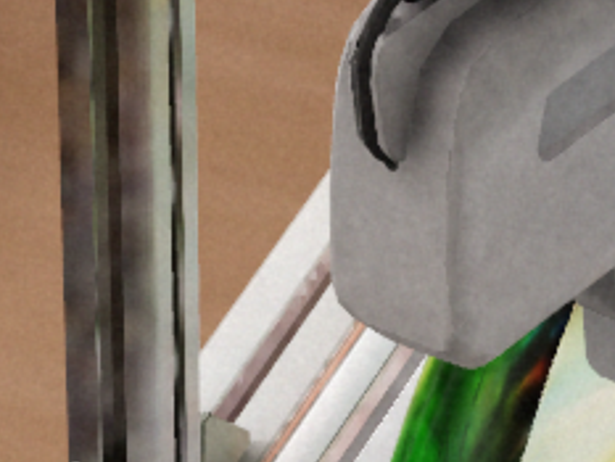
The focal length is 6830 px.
- How far is the spot at [56, 278] from where the picture was taken? Roughly is fine. Say it as you would aloud.
- eleven feet
- How far from the camera would you say the spot at [114, 357] is? Roughly is fine. Say it as you would aloud.
- six feet
- Estimate depth: the spot at [555, 56]. Roughly is fine. Say it as you would aloud.
- four feet
